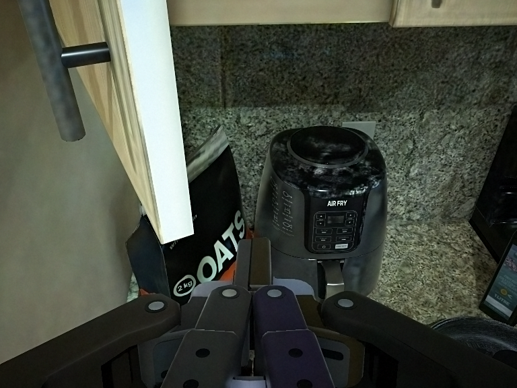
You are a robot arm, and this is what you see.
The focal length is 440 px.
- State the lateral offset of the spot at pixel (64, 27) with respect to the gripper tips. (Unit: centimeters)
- Left: 18.3 centimeters.
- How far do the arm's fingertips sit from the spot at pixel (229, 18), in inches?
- 17.2 inches.
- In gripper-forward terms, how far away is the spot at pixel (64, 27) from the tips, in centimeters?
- 29.4 centimeters.
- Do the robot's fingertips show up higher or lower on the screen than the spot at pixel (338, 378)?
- Higher.
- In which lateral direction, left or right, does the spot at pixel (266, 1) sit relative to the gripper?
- Right.
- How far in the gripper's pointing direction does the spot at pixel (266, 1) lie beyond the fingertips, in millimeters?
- 417 millimeters.
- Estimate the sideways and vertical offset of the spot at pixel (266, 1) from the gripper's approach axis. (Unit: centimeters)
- Right: 1.1 centimeters / up: 13.3 centimeters.
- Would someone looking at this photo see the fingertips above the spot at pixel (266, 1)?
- No.
